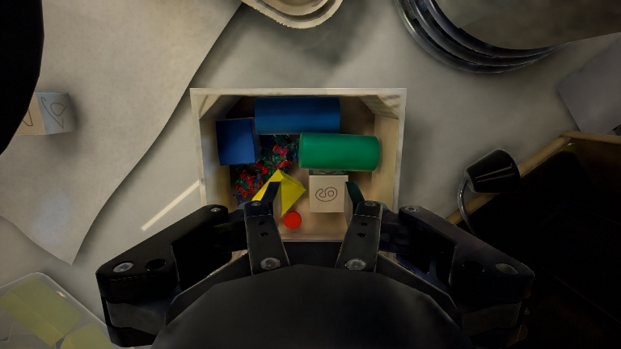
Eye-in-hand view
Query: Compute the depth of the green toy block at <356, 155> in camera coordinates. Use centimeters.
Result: 20.6 centimeters
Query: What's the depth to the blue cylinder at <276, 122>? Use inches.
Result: 8.0 inches
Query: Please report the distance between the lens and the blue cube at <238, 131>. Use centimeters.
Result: 20.7 centimeters
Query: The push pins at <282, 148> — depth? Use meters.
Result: 0.232 meters
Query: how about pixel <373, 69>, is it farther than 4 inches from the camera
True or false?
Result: true
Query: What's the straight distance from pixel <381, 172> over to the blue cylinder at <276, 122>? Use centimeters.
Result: 8.6 centimeters
